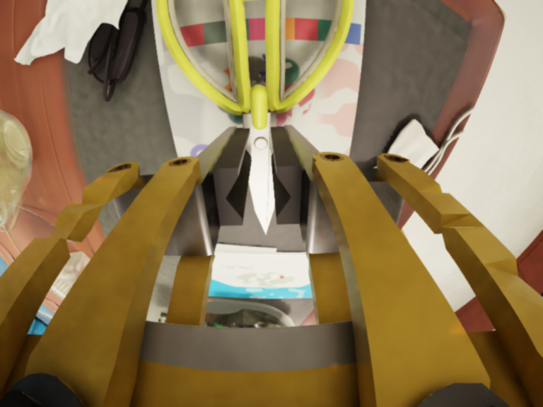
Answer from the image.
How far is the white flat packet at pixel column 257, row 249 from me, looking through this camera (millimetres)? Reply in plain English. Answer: Relative to the camera, the white flat packet at pixel column 257, row 249 sits at a depth of 246 mm.
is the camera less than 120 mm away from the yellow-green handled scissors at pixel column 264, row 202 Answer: no
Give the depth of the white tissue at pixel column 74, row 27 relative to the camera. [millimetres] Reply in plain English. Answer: From the lens, the white tissue at pixel column 74, row 27 is about 80 mm away.
